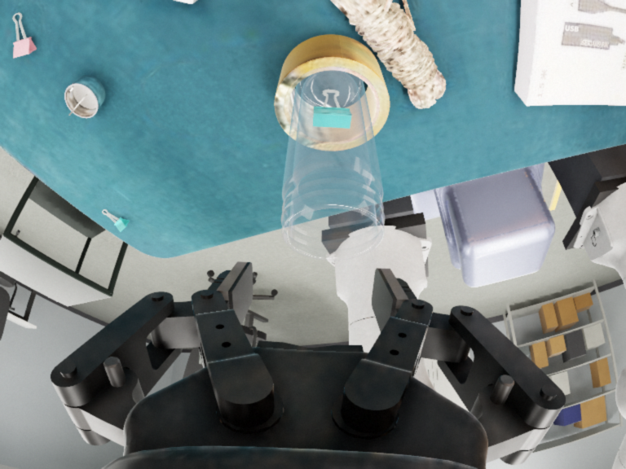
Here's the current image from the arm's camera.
Question: Find the distance between the pink binder clip at 22,46 and the camera.
A) 98 mm
B) 185 mm
Answer: B

Question: I'm trying to figure out if the clear container at 322,153 or the yellow tape roll at 332,49 is closer to the camera. Which?
A) the yellow tape roll
B) the clear container
Answer: B

Question: Can you tell how far the round silver metal container at 90,88 is from the camera?
A) 248 mm
B) 89 mm
C) 148 mm
Answer: A

Question: what depth is the spot at 517,243 at
A) 940 mm
B) 479 mm
Answer: B

